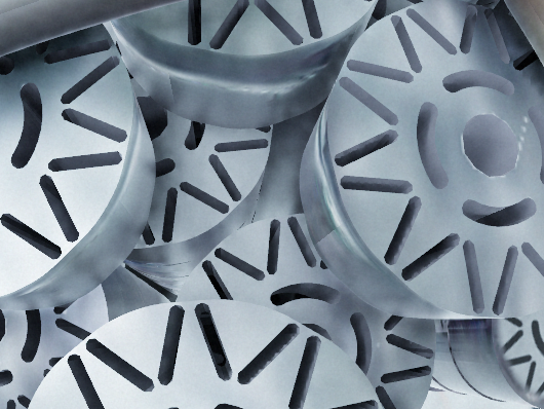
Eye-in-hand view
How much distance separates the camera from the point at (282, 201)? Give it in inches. It's about 11.2 in away.
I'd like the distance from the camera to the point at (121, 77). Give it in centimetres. Somewhere near 10.0 cm.
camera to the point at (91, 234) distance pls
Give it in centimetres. The depth is 9.4 cm.
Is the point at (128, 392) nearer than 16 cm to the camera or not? yes
